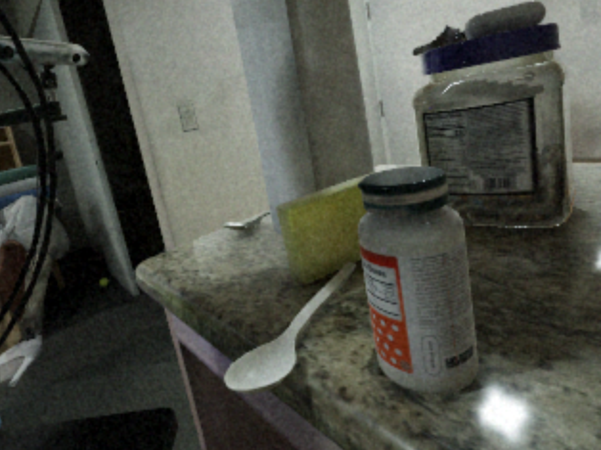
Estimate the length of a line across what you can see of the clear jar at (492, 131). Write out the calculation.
Real span ~ 14.5 cm
Edges: (489, 63), (497, 225)
Apparent span = sqrt((497 - 489)**2 + (225 - 63)**2) = 162 px
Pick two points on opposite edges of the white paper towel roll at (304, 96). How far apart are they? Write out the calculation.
Real span ~ 12.5 cm
Edges: (250, 106), (361, 86)
Apparent span = sqrt((361 - 250)**2 + (106 - 86)**2) = 113 px
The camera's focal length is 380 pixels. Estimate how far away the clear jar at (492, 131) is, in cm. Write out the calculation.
Distance from the camera = focal length * real span / apparent span = 380 * 14.5 / 162 = 34.0 cm
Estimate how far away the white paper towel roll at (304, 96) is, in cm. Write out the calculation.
Distance from the camera = focal length * real span / apparent span = 380 * 12.5 / 113 = 42.0 cm
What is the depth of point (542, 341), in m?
0.206
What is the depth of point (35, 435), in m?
0.529
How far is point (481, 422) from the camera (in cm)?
16.7
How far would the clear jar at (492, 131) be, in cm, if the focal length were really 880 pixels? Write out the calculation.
Distance from the camera = focal length * real span / apparent span = 880 * 14.5 / 162 = 78.8 cm
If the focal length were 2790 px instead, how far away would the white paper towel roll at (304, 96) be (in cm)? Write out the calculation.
Distance from the camera = focal length * real span / apparent span = 2790 * 12.5 / 113 = 308.6 cm
